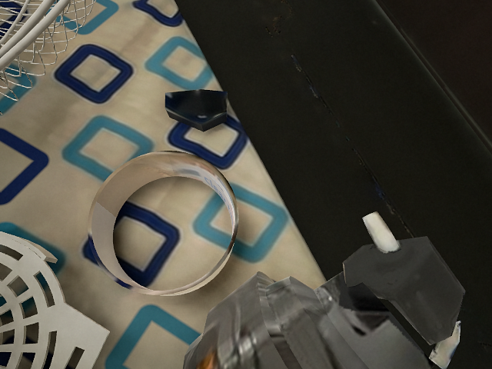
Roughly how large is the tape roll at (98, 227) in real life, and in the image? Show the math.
True span: about 8.3 cm
Edge pixels: (87, 223), (238, 223)
Apparent span = 238 - 87 = 151 px
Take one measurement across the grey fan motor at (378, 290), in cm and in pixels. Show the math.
True span: about 10.2 cm
Edge pixels: (234, 290), (465, 290)
Apparent span = 465 - 234 = 231 px
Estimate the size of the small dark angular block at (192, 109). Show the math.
True span: about 4.3 cm
Edge pixels: (165, 108), (226, 111)
Apparent span = sqrt((226 - 165)^2 + (111 - 108)^2) = 61 px
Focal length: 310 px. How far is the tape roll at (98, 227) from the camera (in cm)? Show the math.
Distance from the camera = focal length * true span / apparent span = 310 * 8.3 / 151 = 17.0 cm
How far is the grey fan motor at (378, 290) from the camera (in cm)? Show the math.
Distance from the camera = focal length * true span / apparent span = 310 * 10.2 / 231 = 13.7 cm
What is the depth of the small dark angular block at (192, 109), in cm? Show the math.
Distance from the camera = focal length * true span / apparent span = 310 * 4.3 / 61 = 21.9 cm
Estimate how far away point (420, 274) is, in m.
0.127
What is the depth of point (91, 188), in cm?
20.5
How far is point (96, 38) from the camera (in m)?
0.248
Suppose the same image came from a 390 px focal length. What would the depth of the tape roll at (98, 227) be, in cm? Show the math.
Distance from the camera = focal length * true span / apparent span = 390 * 8.3 / 151 = 21.4 cm
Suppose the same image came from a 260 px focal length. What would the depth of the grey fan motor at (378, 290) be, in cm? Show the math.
Distance from the camera = focal length * true span / apparent span = 260 * 10.2 / 231 = 11.5 cm
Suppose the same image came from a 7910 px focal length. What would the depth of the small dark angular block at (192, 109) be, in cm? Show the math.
Distance from the camera = focal length * true span / apparent span = 7910 * 4.3 / 61 = 557.6 cm
